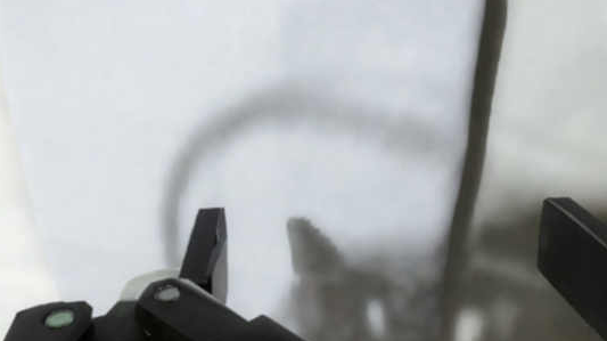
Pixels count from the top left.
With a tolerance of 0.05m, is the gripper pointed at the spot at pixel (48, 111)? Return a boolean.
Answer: False
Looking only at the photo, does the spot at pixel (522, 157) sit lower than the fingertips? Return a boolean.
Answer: False
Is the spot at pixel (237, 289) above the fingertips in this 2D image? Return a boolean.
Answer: False
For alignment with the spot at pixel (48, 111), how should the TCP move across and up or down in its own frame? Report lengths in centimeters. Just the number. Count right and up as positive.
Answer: -10.9, 1.7
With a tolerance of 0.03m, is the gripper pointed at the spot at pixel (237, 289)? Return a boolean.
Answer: False
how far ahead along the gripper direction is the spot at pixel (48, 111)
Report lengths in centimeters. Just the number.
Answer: 5.3
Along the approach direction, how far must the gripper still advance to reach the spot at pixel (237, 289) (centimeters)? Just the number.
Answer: 4.6
